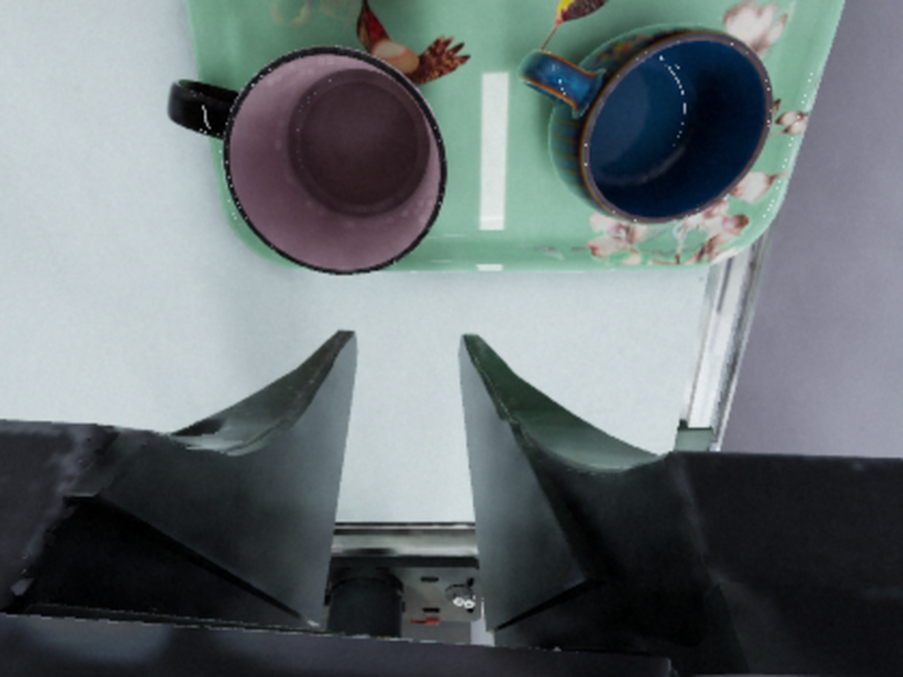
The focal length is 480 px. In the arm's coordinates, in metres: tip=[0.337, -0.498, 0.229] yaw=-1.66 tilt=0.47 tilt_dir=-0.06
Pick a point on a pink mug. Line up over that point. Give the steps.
Pink mug: pixel (314, 198)
Going straight down, the gripper lands at: (419, 203)
Gap right in the image ≈ -0.060 m
Gap up in the image ≈ 0.005 m
Image right, in the arm's axes = (cos(yaw), sin(yaw)) = (cos(-1.66), sin(-1.66)) = (-0.089, -0.996)
Image up, in the arm's axes = (-sin(yaw), cos(yaw)) = (0.996, -0.089)
Move = gap right * image right + gap up * image up = -0.060 * (-0.089, -0.996) + 0.005 * (0.996, -0.089) = (0.010, 0.059) m
Goal = tip + move = (0.337, -0.498) + (0.010, 0.059) = (0.347, -0.439) m
Distance to move = sqrt(0.010^2 + 0.059^2) = 0.060 m
Lined up before moving (within 0.02 m)? 0.060 >= 0.02, so no
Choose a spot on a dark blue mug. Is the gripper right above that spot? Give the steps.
Dark blue mug: pixel (706, 95)
Going straight down, the gripper lands at: (419, 203)
Gap right in the image ≈ 0.142 m
Gap up in the image ≈ 0.062 m
Image right, in the arm's axes = (cos(yaw), sin(yaw)) = (cos(-1.66), sin(-1.66)) = (-0.089, -0.996)
Image up, in the arm's axes = (-sin(yaw), cos(yaw)) = (0.996, -0.089)
Move = gap right * image right + gap up * image up = 0.142 * (-0.089, -0.996) + 0.062 * (0.996, -0.089) = (0.049, -0.147) m
Goal = tip + move = (0.337, -0.498) + (0.049, -0.147) = (0.386, -0.645) m
Distance to move = sqrt(0.049^2 + (-0.147)^2) = 0.155 m
Lined up (within 0.02 m)? 0.155 >= 0.02, so no
